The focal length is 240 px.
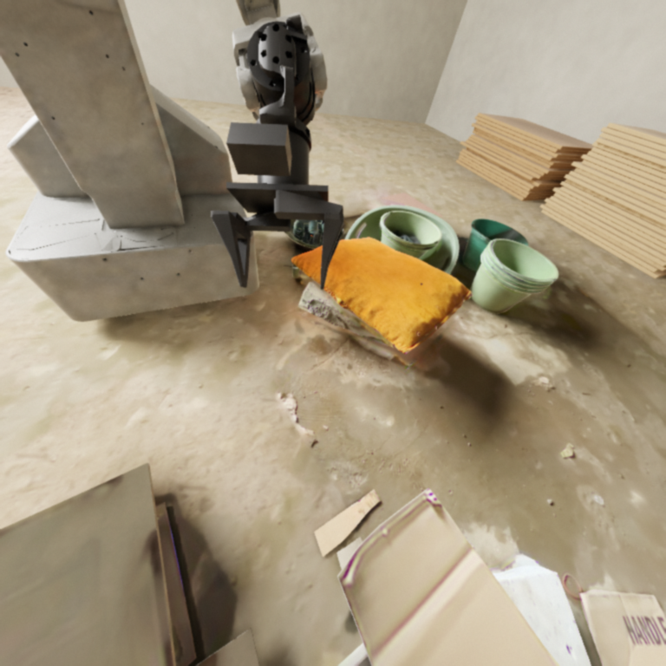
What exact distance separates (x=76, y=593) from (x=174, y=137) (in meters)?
0.891

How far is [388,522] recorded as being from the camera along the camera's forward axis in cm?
15.4

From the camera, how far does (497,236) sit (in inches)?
46.68

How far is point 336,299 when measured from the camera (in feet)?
2.062

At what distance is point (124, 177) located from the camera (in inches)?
21.13

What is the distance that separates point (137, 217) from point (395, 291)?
0.662 m

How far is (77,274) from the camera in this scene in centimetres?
54.8

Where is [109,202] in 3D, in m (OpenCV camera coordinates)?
(-0.511, -0.298, 0.559)

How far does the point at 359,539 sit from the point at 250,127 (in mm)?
634

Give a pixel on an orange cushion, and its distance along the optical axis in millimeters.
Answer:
[395, 295], 606 millimeters

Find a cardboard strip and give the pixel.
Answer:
(355, 512)

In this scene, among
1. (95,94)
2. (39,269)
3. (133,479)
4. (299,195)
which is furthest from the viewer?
(39,269)

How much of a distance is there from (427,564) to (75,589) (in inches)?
7.15

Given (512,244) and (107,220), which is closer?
(107,220)

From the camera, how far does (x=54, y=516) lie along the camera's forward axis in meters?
0.131

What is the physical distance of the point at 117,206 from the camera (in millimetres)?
571

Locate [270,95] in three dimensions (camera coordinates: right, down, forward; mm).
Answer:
(-63, -241, 249)

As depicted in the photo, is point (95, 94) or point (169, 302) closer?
point (95, 94)

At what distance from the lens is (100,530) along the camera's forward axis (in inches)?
5.15
